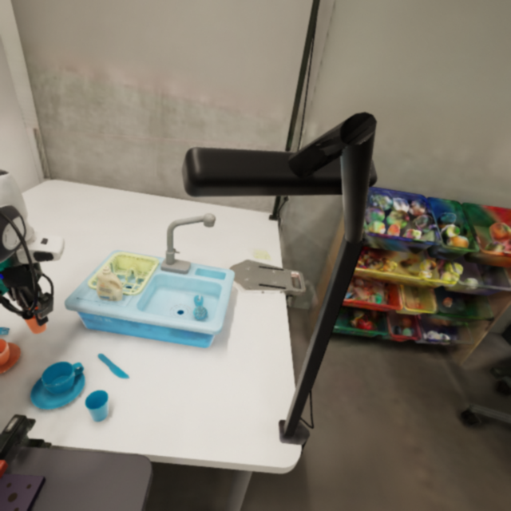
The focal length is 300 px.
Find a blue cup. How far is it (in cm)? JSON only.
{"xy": [65, 374], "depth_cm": 66.3}
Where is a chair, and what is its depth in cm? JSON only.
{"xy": [467, 415], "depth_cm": 143.9}
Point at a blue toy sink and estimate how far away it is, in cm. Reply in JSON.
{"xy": [153, 305], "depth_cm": 83.8}
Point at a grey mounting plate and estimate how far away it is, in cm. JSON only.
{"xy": [255, 279], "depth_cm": 105.2}
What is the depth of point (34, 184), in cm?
144.8
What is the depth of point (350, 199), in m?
0.252
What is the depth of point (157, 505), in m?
1.015
